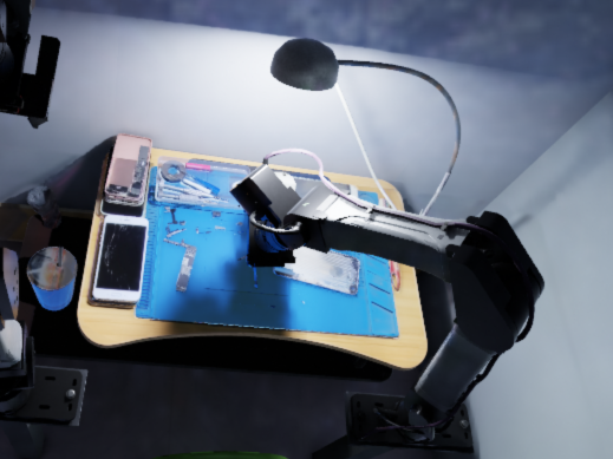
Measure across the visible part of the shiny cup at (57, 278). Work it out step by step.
Physical span ≈ 8.3 cm
Edge pixels: (28, 278), (75, 278)
Span in the image = 75 - 28 = 47 px
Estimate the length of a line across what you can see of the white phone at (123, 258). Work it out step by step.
Physical span ≈ 7.7 cm
Edge pixels: (98, 255), (145, 261)
Span in the image = √((145 - 98)² + (261 - 255)²) = 47 px
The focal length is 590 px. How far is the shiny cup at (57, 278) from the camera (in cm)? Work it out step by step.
Depth = focal length × physical span / span in the image = 590 × 8.3 / 47 = 104.2 cm
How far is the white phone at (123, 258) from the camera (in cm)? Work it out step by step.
Depth = focal length × physical span / span in the image = 590 × 7.7 / 47 = 96.7 cm
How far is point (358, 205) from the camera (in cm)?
73.8
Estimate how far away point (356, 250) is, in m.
0.747
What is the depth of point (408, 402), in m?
0.860
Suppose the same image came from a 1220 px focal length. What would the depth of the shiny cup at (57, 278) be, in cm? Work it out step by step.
Depth = focal length × physical span / span in the image = 1220 × 8.3 / 47 = 215.4 cm
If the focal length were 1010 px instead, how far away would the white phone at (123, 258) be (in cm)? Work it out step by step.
Depth = focal length × physical span / span in the image = 1010 × 7.7 / 47 = 165.5 cm
